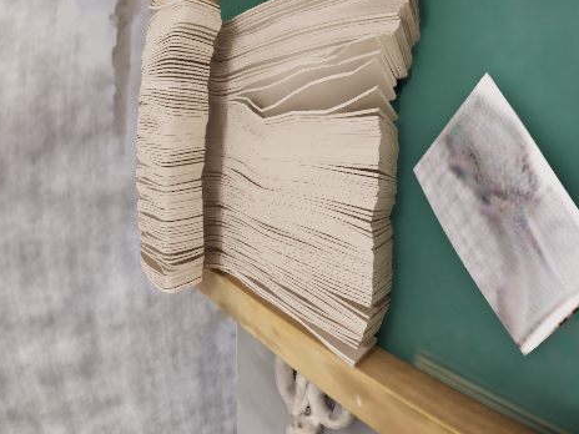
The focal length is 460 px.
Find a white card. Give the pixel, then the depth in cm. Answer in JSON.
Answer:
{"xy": [476, 181], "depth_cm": 17.4}

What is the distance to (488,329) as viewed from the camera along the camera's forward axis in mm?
184

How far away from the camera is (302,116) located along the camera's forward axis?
0.797 feet

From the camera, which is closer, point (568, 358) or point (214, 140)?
point (568, 358)

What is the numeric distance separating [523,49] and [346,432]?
30.1 centimetres

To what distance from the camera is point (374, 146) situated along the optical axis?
0.202m

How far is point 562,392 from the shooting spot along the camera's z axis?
0.154 meters

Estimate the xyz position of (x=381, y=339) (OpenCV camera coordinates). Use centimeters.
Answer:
(5.1, 6.9, 24.6)

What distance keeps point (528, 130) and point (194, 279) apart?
25.3 centimetres

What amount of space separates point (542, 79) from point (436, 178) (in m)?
0.065

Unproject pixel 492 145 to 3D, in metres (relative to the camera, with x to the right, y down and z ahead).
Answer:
(0.080, -0.029, 0.166)

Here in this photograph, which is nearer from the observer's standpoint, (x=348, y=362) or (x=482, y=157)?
(x=482, y=157)

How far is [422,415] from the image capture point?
188mm

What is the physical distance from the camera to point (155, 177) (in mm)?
316

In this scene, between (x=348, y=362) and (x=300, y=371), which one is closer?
(x=348, y=362)

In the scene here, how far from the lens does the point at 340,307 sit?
23.6 centimetres

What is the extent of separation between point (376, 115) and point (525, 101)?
0.069m

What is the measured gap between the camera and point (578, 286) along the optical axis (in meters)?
0.144
